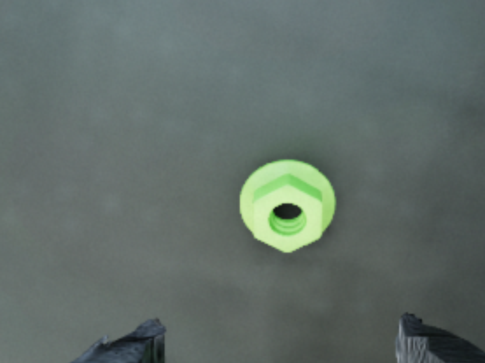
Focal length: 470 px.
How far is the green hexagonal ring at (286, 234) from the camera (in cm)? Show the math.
Physical size ≈ 3.4 cm
Opposite edges: (246, 224), (329, 183)
Size in pixels = √((329 - 246)² + (224 - 183)²) = 93 px
Depth = focal length · physical size / size in pixels = 470 · 3.4 / 93 = 17.2 cm
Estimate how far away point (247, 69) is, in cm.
15.4
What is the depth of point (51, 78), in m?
0.16
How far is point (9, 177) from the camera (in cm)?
17.3
